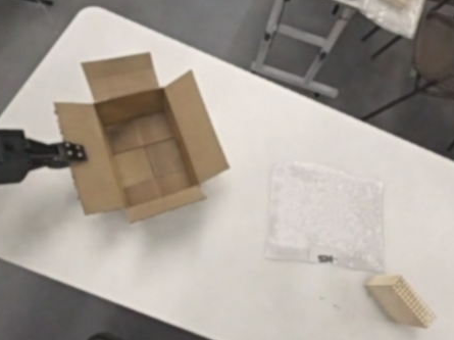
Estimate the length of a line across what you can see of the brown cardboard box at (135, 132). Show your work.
Physical size ≈ 22.4 cm
Endpoints: (85, 149), (207, 110)
Size in pixels = sqrt((207 - 85)^2 + (149 - 110)^2) = 128 px
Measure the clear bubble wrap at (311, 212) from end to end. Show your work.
Physical size ≈ 26.4 cm
Endpoints: (270, 208), (381, 221)
Size in pixels = sqrt((381 - 270)^2 + (221 - 208)^2) = 112 px
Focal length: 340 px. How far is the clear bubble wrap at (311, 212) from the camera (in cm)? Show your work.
Distance = focal length * physical size / size in pixels = 340 * 26.4 / 112 = 80.1 cm
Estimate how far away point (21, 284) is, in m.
1.303
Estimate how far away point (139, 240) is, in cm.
66.8
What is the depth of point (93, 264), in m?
0.638
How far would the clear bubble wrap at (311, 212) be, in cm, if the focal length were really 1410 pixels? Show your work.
Distance = focal length * physical size / size in pixels = 1410 * 26.4 / 112 = 332.4 cm
